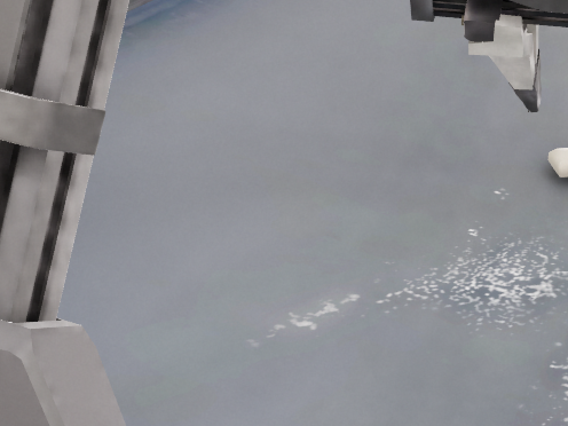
How far does the spot at (247, 362) lie from the point of view of this shot? 77.8 centimeters
What's the distance to the spot at (269, 25) from the camera position? 108.6 centimeters
I'd like the distance from the camera to the spot at (250, 91). 100.8 centimeters
Can you tell if the spot at (178, 37) is more than 140 centimeters away from the camera? Return a boolean. false
